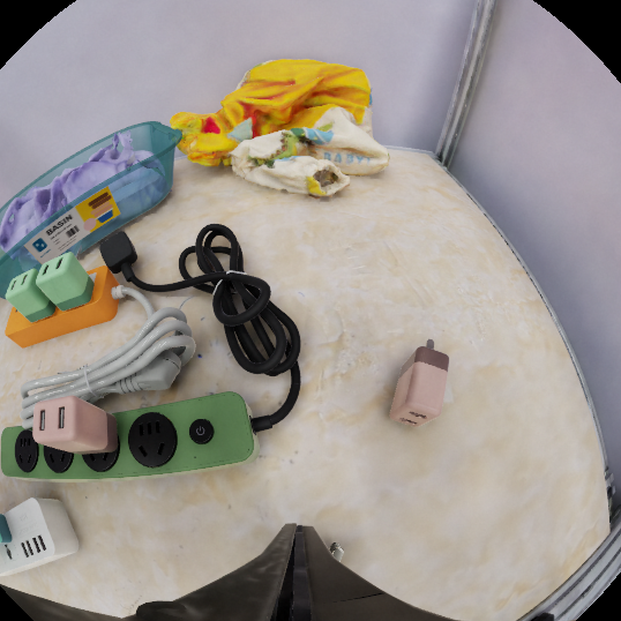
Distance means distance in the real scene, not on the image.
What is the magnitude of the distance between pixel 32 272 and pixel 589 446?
1.924ft

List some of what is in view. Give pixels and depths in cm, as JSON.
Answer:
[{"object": "orange power strip", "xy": [91, 312], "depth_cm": 20.1}, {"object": "white power strip", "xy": [54, 514], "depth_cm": 10.1}, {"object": "pink plug", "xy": [419, 387], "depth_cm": 15.9}, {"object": "green plug", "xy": [76, 290], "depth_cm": 17.6}, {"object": "green power strip", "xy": [227, 441], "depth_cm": 14.6}]

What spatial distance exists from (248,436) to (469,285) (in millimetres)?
265

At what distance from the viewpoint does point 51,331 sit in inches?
7.69

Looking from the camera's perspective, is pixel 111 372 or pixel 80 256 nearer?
pixel 111 372

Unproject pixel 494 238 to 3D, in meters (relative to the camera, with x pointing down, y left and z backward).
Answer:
(-0.108, -0.266, -0.328)

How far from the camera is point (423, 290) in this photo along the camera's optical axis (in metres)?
0.260

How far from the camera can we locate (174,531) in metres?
0.129

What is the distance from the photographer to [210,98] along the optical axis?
0.368 meters

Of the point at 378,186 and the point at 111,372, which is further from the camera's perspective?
the point at 378,186

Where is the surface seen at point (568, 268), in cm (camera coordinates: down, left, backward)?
(-7.0, -38.0, -27.7)

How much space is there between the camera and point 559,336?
24.0 cm

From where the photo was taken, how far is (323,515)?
147 millimetres

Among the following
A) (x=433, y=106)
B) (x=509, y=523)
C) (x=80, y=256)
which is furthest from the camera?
(x=433, y=106)

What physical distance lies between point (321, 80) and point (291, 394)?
0.407m

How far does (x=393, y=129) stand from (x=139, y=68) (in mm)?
498

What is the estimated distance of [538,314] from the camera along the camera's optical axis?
25.6 cm

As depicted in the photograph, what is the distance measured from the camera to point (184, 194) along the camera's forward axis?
34.1 cm
